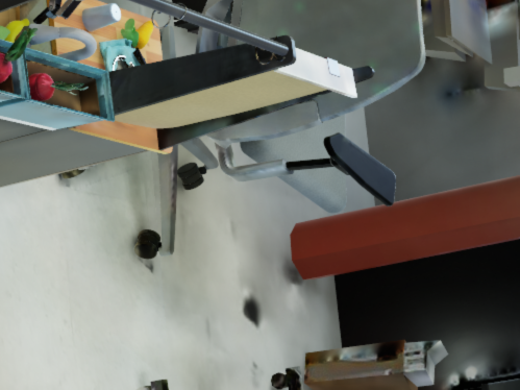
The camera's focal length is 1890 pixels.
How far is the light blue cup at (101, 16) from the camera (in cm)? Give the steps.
Real size ~ 7.9 cm
Edge pixels: (82, 21), (120, 13)
Size in pixels = sqrt((120 - 82)**2 + (21 - 13)**2) = 39 px
Distance = focal length * real size / size in pixels = 1890 * 7.9 / 39 = 382.8 cm
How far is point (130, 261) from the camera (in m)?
4.838
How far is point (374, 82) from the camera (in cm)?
420.2
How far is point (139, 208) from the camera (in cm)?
492.4
